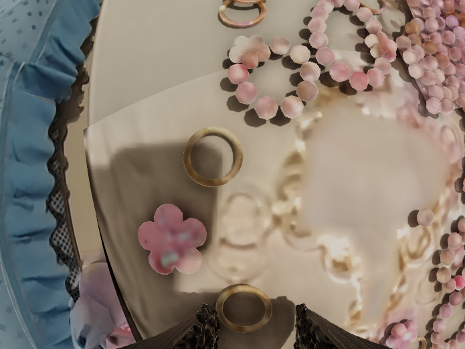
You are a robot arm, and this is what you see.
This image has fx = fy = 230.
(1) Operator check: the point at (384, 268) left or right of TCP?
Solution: right
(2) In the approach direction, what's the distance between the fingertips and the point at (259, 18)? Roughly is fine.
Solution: ~2 centimetres
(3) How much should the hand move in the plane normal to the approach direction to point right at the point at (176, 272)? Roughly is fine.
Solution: 3 centimetres left, then 2 centimetres up
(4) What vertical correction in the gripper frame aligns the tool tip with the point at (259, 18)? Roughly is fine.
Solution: 13 centimetres up
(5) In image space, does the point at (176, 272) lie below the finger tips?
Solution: no
